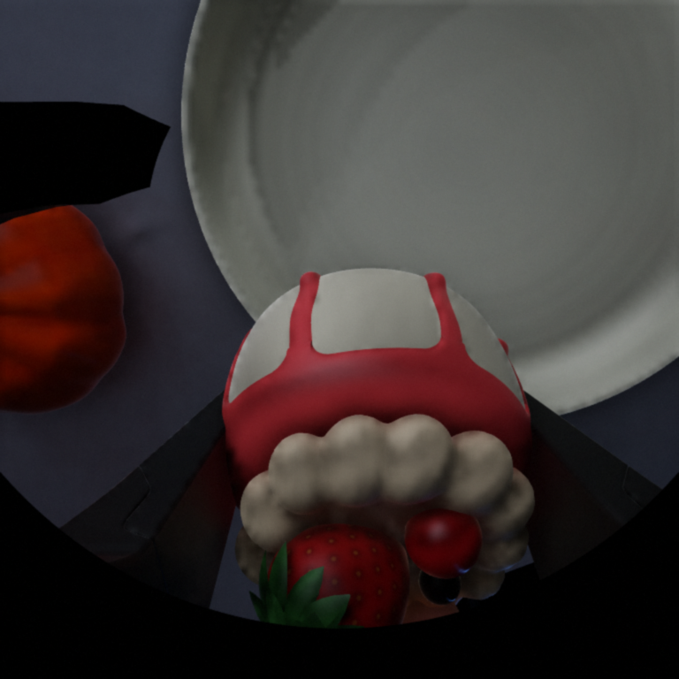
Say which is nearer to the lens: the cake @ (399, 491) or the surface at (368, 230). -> the cake @ (399, 491)
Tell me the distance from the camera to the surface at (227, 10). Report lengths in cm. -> 17.3cm
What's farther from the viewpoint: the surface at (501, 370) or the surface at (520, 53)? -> the surface at (520, 53)
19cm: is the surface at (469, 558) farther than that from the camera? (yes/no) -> no
